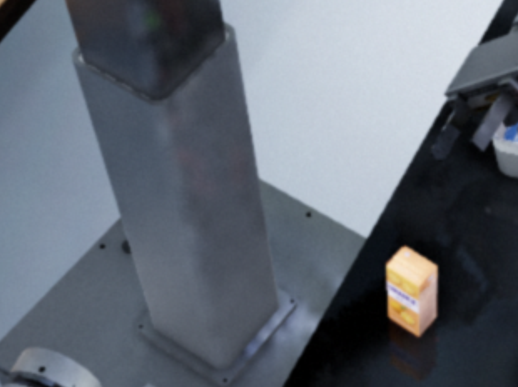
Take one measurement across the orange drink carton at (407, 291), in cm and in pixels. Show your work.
Physical size ~ 5.9 cm
Edges: (387, 291), (436, 291)
Size in the image = 436 - 387 = 49 px
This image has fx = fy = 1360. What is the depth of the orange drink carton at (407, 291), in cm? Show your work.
Depth = focal length * physical size / size in the image = 1360 * 5.9 / 49 = 163.8 cm
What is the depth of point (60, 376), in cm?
81.9
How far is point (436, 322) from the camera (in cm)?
170.8
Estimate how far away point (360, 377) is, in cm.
166.5
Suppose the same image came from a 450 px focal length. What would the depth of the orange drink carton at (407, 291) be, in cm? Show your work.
Depth = focal length * physical size / size in the image = 450 * 5.9 / 49 = 54.2 cm
